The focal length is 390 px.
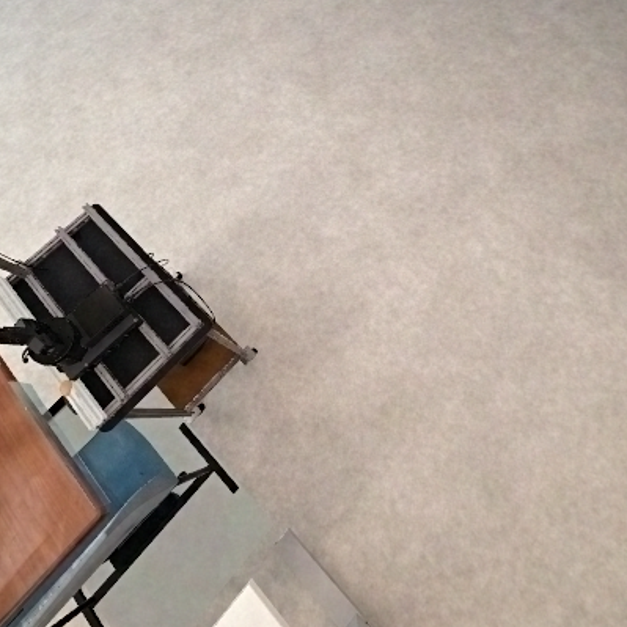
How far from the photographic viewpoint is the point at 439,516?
4.661ft

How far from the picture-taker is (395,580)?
4.556 feet

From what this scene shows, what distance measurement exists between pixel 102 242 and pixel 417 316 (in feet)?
3.728

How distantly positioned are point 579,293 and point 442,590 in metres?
1.120

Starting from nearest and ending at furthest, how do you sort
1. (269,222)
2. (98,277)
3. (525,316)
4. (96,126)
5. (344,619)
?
1. (98,277)
2. (344,619)
3. (525,316)
4. (269,222)
5. (96,126)

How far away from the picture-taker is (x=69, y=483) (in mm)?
853

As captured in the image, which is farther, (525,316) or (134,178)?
(134,178)

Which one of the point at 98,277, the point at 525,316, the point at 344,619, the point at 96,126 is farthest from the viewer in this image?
the point at 96,126

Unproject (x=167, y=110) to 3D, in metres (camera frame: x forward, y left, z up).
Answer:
(1.852, 0.768, 1.076)

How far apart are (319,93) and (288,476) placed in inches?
67.66

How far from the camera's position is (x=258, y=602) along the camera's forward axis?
2.426ft

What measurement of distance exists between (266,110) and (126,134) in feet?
2.422

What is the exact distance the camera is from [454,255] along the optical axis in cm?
161.0

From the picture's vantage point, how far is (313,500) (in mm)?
1444

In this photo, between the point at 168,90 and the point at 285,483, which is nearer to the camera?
the point at 285,483

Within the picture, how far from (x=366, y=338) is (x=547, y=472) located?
2.317 ft

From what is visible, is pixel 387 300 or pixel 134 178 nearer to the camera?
pixel 387 300

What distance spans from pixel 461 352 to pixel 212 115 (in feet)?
5.226

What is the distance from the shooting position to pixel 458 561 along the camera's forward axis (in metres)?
1.393

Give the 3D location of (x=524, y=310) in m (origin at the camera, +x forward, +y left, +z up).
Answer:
(1.551, -0.793, 0.035)

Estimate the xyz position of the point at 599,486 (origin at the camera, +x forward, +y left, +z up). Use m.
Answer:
(1.421, -0.907, -0.524)

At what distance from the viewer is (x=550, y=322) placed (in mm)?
1537

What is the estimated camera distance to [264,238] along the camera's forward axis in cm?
166.5
